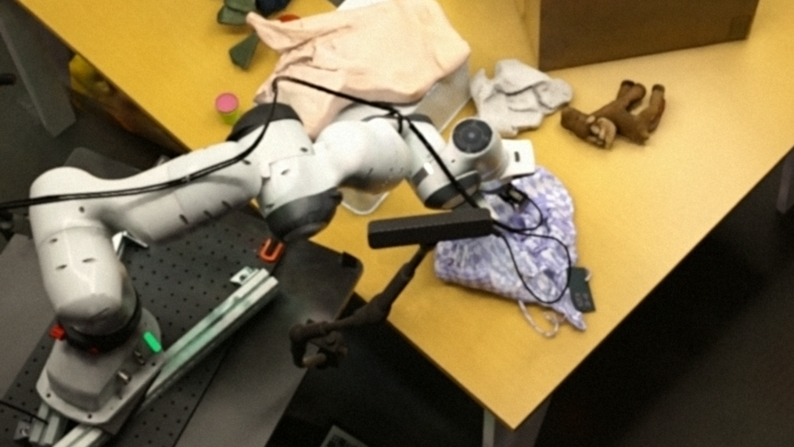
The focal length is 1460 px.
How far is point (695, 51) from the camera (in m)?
3.08
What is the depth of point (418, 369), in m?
3.51
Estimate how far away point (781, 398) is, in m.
3.50
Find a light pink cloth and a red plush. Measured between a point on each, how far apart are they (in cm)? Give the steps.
Light pink cloth: pixel (407, 45), depth: about 279.0 cm
Red plush: pixel (242, 1), depth: about 300.8 cm
Offset in the image plane: about 37.3 cm
Depth offset = 300.8 - 279.0 = 21.8 cm
Total distance = sqrt(offset in the image plane^2 + depth offset^2) = sqrt(37.3^2 + 21.8^2) = 43.2 cm
